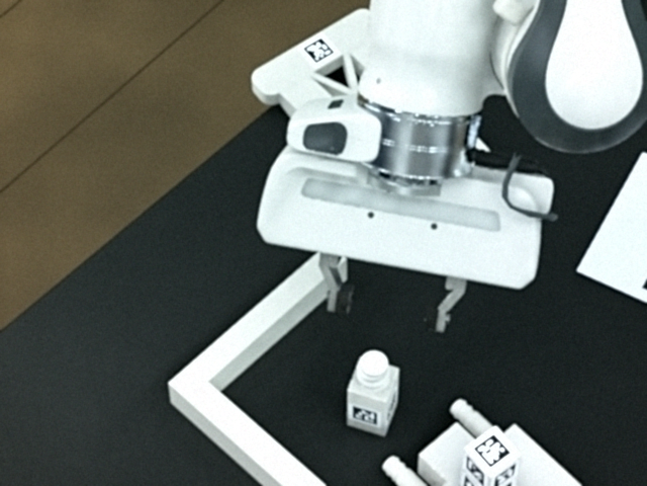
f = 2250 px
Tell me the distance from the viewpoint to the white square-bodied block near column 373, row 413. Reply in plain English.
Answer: The depth is 1.67 m.
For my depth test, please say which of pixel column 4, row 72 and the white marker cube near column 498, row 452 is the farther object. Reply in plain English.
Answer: Pixel column 4, row 72, I'd say.
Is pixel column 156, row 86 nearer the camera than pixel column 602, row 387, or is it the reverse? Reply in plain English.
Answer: Pixel column 602, row 387 is closer to the camera.
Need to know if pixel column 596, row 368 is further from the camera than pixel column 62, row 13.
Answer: no
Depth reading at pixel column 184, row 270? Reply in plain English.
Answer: About 1.78 m from the camera.
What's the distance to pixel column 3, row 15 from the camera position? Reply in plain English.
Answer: Maybe 2.83 m.
